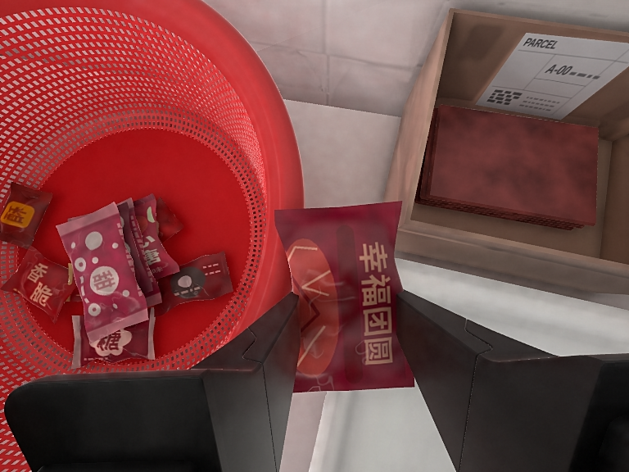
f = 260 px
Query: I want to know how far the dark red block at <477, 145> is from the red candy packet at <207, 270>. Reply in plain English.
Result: The red candy packet at <207, 270> lies at a distance from the dark red block at <477, 145> of about 267 mm.
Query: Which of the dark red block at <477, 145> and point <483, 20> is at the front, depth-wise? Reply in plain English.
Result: Of point <483, 20> and the dark red block at <477, 145>, the one nearer the lens is point <483, 20>.
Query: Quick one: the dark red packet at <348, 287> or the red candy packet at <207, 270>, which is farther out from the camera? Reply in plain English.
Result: Between the red candy packet at <207, 270> and the dark red packet at <348, 287>, the greater distance from the camera belongs to the red candy packet.
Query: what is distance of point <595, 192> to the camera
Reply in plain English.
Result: The distance between the camera and point <595, 192> comes out to 219 mm.
